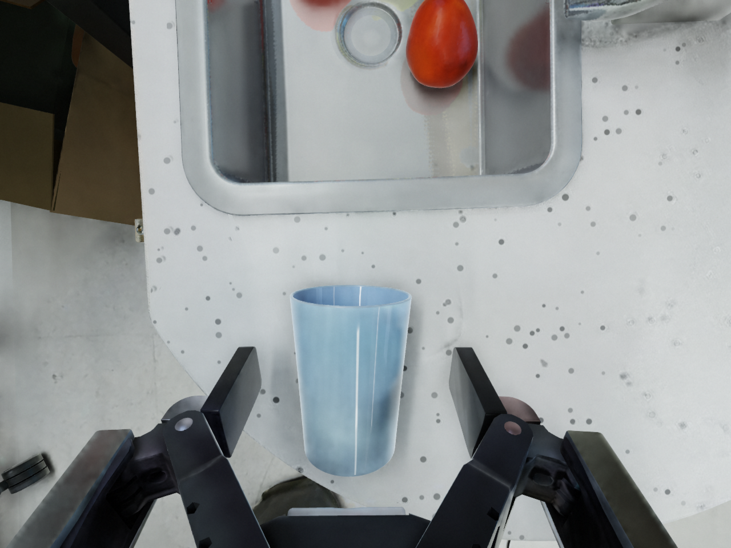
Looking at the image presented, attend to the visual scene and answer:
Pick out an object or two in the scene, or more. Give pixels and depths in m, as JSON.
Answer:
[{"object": "light blue cup", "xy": [366, 346], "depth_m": 0.116}, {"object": "red fruit", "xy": [453, 52], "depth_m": 0.188}]

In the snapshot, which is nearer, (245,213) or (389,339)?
(389,339)

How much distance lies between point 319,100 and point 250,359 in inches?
6.83

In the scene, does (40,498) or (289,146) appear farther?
(40,498)

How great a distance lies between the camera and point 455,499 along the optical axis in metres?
0.075

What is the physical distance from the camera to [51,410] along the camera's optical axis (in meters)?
0.742

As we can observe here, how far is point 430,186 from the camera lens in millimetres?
157

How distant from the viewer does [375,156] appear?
224 millimetres

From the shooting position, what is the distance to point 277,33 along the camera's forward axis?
22.1 cm

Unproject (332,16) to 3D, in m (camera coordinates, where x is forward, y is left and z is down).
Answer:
(0.221, 0.021, -0.168)

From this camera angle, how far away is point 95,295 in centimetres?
73.2

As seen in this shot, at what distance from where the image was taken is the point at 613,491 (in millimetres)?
82

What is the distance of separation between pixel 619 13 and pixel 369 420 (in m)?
0.182

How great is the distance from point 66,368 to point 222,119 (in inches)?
33.96

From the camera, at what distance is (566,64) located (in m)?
0.155

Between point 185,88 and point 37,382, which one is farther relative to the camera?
point 37,382

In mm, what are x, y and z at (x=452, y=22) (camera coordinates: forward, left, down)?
(182, -47, -135)

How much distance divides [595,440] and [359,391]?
0.233ft
